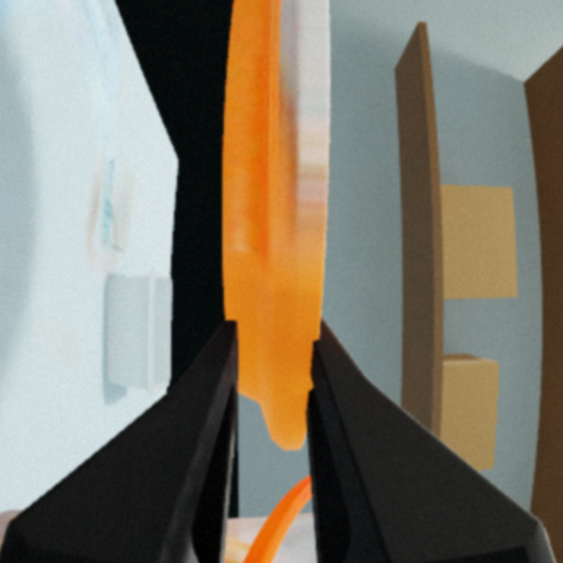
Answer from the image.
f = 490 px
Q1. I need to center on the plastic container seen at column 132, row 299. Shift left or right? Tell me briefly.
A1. Easy: left.

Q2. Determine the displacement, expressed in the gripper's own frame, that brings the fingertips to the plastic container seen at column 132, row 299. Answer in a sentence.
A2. The gripper should go 12.4 cm to the left, 16.8 cm down and 21.5 cm forward.

